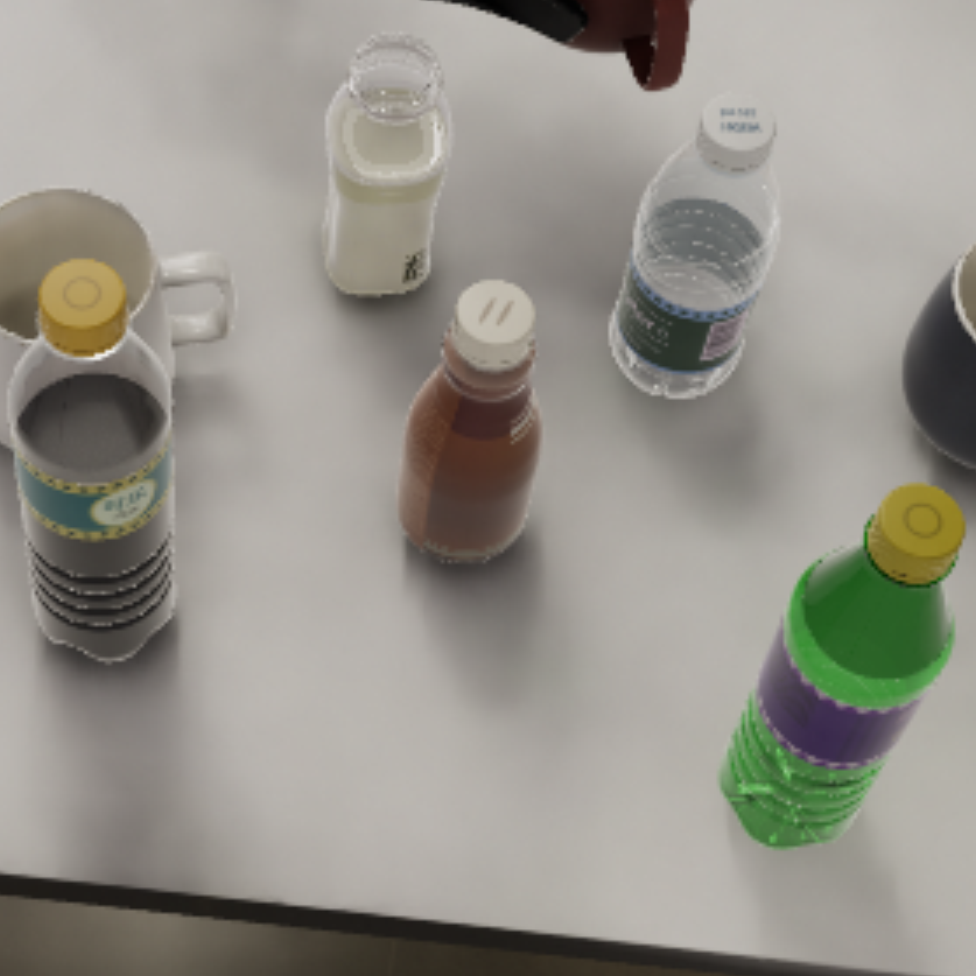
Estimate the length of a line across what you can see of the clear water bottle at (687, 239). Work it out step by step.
Physical span ~ 5.9 cm
Edge pixels: (637, 223), (769, 267)
Apparent span = sqrt((769 - 637)**2 + (267 - 223)**2) = 139 px
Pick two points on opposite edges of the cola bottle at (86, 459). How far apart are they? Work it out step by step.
Physical span ~ 5.8 cm
Edge pixels: (14, 463), (170, 456)
Apparent span = sqrt((170 - 14)**2 + (463 - 456)**2) = 156 px
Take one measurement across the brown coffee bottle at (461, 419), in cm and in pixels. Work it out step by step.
Physical span ~ 5.4 cm
Edge pixels: (409, 413), (541, 429)
Apparent span = sqrt((541 - 409)**2 + (429 - 413)**2) = 133 px
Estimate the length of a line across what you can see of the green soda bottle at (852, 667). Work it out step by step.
Physical span ~ 5.8 cm
Edge pixels: (777, 630), (921, 702)
Apparent span = sqrt((921 - 777)**2 + (702 - 630)**2) = 161 px
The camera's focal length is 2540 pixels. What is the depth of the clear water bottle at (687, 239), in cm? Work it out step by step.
Distance = focal length * physical span / apparent span = 2540 * 5.9 / 139 = 107.8 cm
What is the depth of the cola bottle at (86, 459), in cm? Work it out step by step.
Distance = focal length * physical span / apparent span = 2540 * 5.8 / 156 = 94.4 cm
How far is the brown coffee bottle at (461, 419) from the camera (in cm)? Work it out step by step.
Distance = focal length * physical span / apparent span = 2540 * 5.4 / 133 = 103.1 cm
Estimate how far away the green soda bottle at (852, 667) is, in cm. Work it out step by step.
Distance = focal length * physical span / apparent span = 2540 * 5.8 / 161 = 91.5 cm
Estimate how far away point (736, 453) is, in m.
1.151
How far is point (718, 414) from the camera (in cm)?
116.1
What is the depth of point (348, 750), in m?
1.060
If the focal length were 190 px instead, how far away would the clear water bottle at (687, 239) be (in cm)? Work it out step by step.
Distance = focal length * physical span / apparent span = 190 * 5.9 / 139 = 8.1 cm
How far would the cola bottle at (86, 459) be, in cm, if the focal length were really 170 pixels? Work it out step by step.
Distance = focal length * physical span / apparent span = 170 * 5.8 / 156 = 6.3 cm
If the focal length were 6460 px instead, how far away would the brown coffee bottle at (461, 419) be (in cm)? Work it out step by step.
Distance = focal length * physical span / apparent span = 6460 * 5.4 / 133 = 262.3 cm
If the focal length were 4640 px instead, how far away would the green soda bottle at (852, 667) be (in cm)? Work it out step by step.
Distance = focal length * physical span / apparent span = 4640 * 5.8 / 161 = 167.2 cm
